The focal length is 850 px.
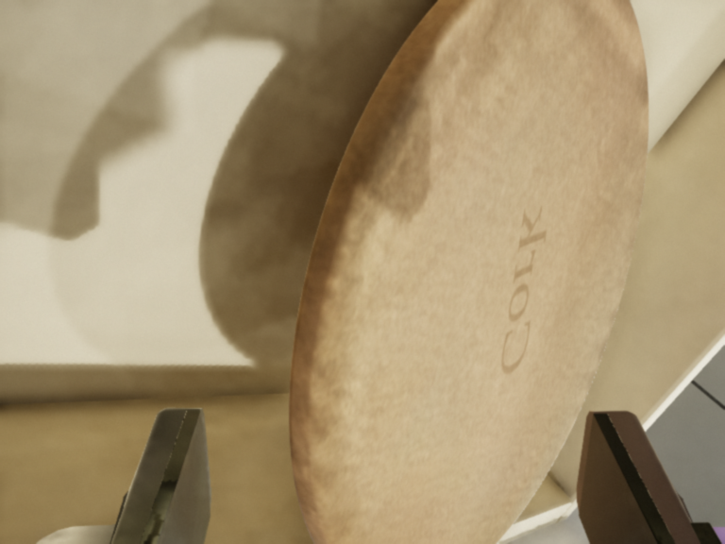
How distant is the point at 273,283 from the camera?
24.3 cm

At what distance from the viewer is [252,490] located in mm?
234

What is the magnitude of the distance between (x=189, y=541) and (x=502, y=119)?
12.5cm

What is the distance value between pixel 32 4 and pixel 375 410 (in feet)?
0.358

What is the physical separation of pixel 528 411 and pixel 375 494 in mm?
85

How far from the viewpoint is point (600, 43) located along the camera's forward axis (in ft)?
0.798

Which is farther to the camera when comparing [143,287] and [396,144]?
[143,287]

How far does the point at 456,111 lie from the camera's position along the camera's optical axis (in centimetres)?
18.9

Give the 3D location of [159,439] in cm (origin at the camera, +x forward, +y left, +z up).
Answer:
(13.4, 3.2, -2.6)

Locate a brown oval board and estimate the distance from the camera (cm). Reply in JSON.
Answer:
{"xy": [454, 301], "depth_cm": 21.2}

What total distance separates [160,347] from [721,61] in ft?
0.852

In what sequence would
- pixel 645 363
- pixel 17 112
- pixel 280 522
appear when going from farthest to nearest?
pixel 645 363
pixel 280 522
pixel 17 112

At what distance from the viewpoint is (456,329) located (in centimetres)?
21.7

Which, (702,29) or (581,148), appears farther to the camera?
(702,29)

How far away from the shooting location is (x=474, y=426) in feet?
0.793

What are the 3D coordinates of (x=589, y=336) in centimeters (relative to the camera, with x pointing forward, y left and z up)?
(30.3, -8.1, -2.3)

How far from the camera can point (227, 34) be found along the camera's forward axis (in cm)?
17.3

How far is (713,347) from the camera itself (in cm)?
34.3
